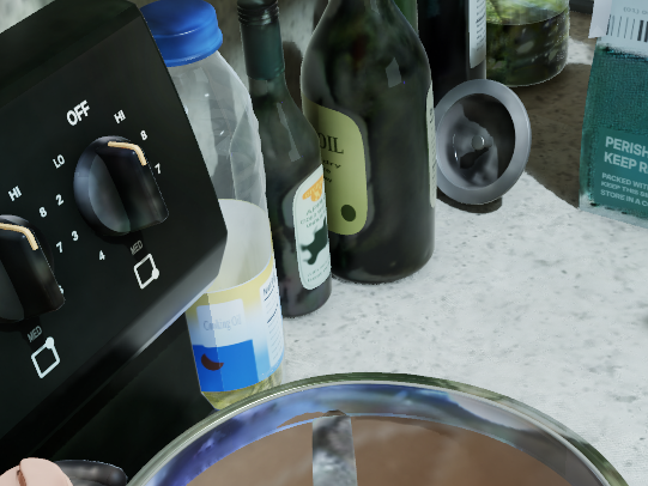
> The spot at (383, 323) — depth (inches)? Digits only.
37.5
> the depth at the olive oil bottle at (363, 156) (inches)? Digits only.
36.2
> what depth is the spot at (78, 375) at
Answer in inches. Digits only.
25.0
